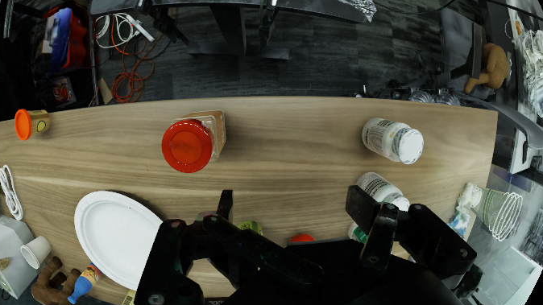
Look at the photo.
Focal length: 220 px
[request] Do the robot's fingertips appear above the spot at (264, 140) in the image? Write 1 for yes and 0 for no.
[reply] 0
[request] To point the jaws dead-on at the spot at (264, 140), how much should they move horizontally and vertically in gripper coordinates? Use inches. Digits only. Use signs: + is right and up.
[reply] -0.4, 0.6
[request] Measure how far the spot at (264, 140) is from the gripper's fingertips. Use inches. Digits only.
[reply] 4.8
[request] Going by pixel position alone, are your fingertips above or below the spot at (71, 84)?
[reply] below
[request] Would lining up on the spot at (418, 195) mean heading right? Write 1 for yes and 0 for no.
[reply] 1
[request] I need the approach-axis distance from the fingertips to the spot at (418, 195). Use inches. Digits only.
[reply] 4.5
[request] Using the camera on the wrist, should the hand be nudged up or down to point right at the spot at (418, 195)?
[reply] down
